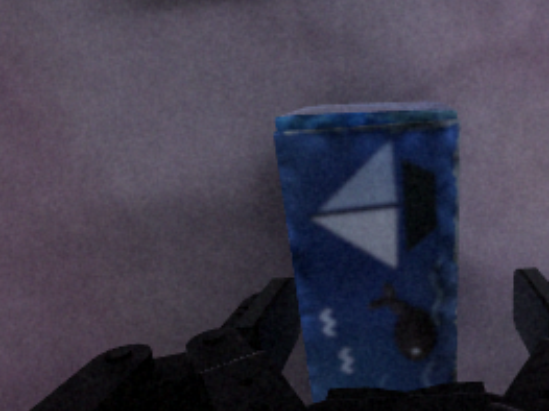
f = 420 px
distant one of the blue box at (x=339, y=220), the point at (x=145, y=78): The point at (x=145, y=78)
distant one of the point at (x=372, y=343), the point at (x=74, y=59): The point at (x=74, y=59)
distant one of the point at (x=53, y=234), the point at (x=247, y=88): The point at (x=53, y=234)
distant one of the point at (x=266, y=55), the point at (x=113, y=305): The point at (x=113, y=305)
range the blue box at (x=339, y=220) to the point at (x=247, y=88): 77 millimeters
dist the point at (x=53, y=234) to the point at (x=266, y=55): 116 millimeters
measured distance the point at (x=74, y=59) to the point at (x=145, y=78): 24 millimeters
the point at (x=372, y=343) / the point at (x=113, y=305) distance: 130 millimeters
